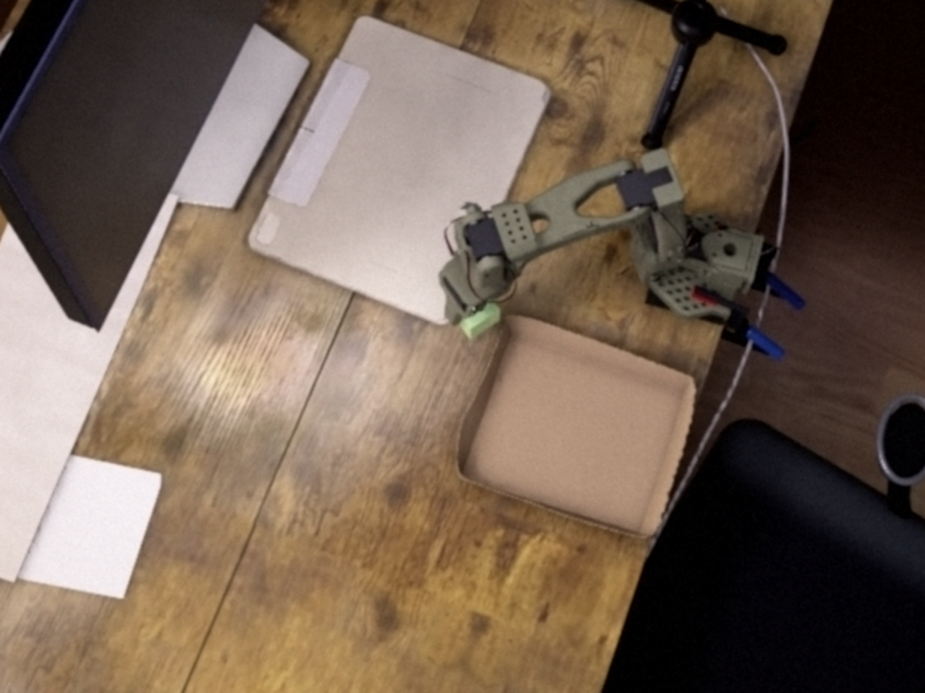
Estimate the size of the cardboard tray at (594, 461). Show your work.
Actual size ≈ 19.9 cm
Edge pixels: (476, 392), (678, 462)
Apparent size = √((678 - 476)² + (462 - 392)²) = 214 px
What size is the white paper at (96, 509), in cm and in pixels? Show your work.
Actual size ≈ 11.6 cm
Edge pixels: (70, 587), (112, 464)
Apparent size = √((112 - 70)² + (587 - 464)²) = 130 px
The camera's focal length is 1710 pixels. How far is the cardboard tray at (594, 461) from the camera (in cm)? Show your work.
Depth = focal length · actual size / apparent size = 1710 · 19.9 / 214 = 159.0 cm
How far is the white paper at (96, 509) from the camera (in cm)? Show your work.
Depth = focal length · actual size / apparent size = 1710 · 11.6 / 130 = 152.6 cm
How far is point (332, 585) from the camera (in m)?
1.552
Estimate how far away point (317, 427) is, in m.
1.611
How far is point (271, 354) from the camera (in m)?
1.639
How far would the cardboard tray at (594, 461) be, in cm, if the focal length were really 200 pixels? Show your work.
Depth = focal length · actual size / apparent size = 200 · 19.9 / 214 = 18.6 cm
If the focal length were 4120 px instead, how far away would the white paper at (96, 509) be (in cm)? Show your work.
Depth = focal length · actual size / apparent size = 4120 · 11.6 / 130 = 367.6 cm
